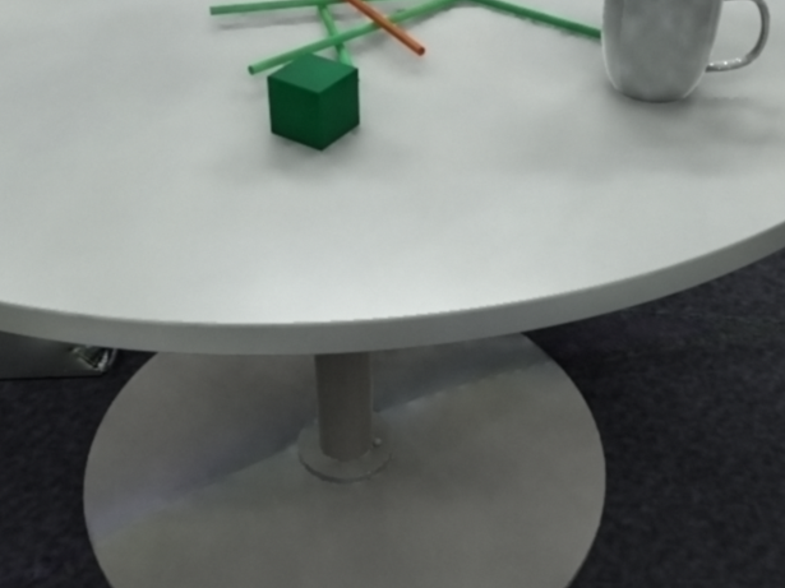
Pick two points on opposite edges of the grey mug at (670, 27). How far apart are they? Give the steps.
True span ≈ 12.9 cm
Endpoints: (601, 27), (769, 27)
Span in pixels = 769 - 601 = 168 px
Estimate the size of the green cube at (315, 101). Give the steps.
True span ≈ 6.8 cm
Endpoints: (268, 104), (359, 99)
Span in pixels = √((359 - 268)² + (104 - 99)²) = 91 px
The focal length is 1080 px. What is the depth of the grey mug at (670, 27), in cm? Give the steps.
Distance = focal length × true span / span in pixels = 1080 × 12.9 / 168 = 82.9 cm
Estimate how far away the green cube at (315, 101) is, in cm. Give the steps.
Distance = focal length × true span / span in pixels = 1080 × 6.8 / 91 = 80.7 cm
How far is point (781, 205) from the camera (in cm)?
73.0
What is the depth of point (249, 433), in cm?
152.9
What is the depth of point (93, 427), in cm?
155.5
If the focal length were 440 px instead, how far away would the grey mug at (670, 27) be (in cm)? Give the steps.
Distance = focal length × true span / span in pixels = 440 × 12.9 / 168 = 33.8 cm
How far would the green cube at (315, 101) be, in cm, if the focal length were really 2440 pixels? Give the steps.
Distance = focal length × true span / span in pixels = 2440 × 6.8 / 91 = 182.3 cm
